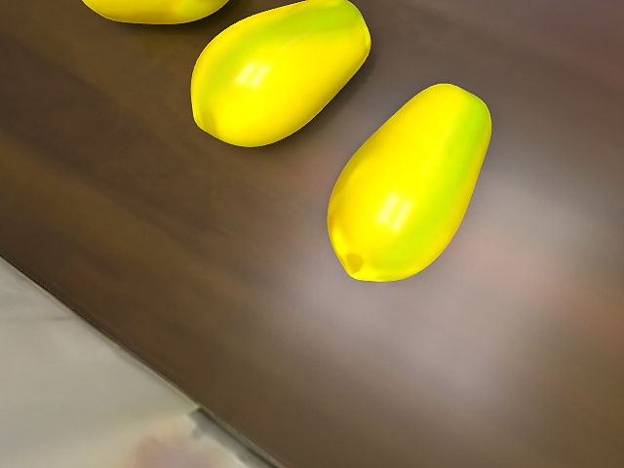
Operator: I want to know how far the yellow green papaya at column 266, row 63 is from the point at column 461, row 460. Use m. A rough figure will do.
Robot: 0.25 meters.
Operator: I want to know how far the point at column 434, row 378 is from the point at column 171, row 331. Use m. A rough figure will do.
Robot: 0.18 meters.
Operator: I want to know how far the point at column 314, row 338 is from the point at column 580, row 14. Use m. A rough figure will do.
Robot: 0.25 meters.
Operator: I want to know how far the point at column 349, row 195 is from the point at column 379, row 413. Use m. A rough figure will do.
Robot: 0.14 meters.
